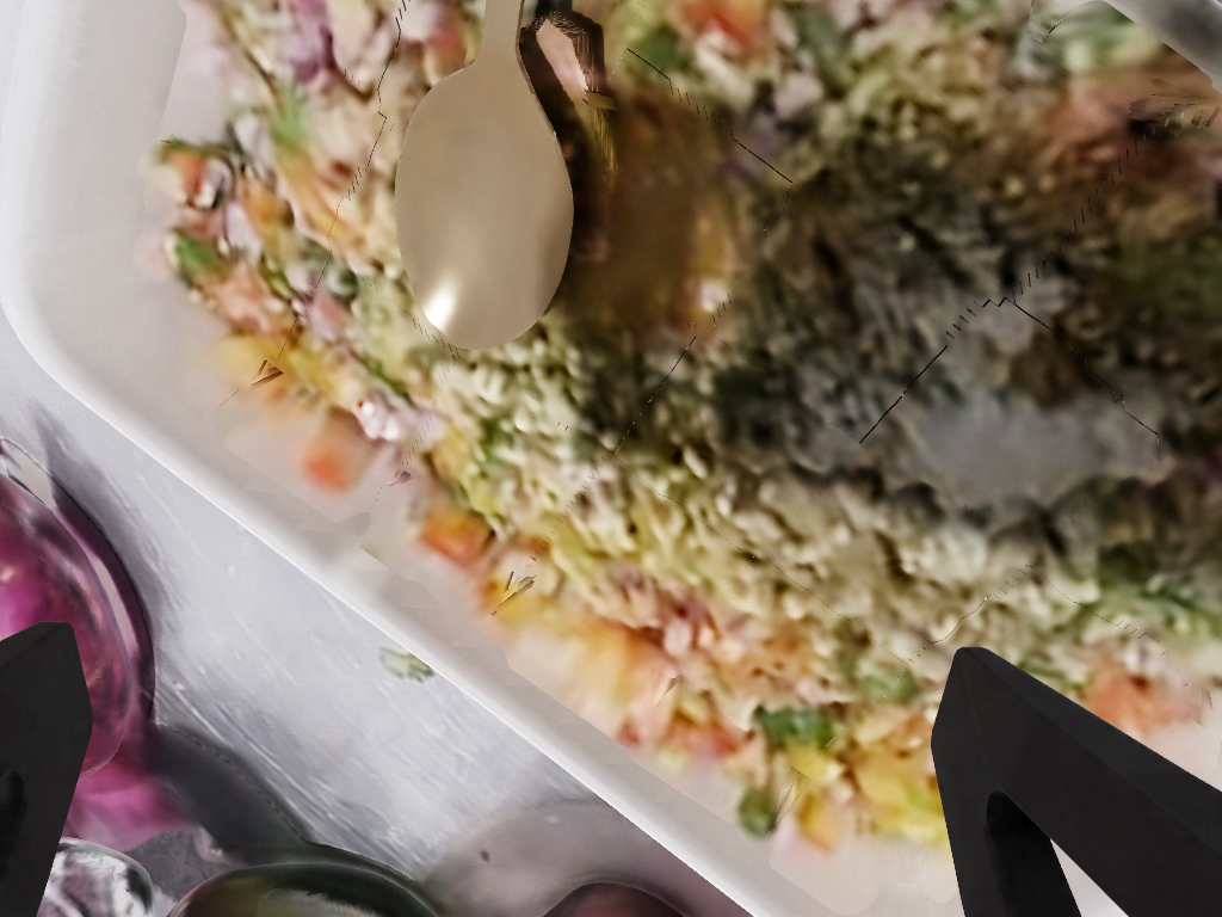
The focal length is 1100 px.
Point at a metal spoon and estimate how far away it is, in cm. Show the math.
Pixel: (492, 167)
Edges: (449, 74), (515, 339)
Apparent size = sqrt((515 - 449)^2 + (339 - 74)^2) = 273 px
Real size ≈ 5.4 cm
Depth = focal length * real size / apparent size = 1100 * 5.4 / 273 = 21.8 cm
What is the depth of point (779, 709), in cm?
25.5
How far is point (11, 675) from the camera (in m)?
0.095
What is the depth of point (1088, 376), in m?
0.194
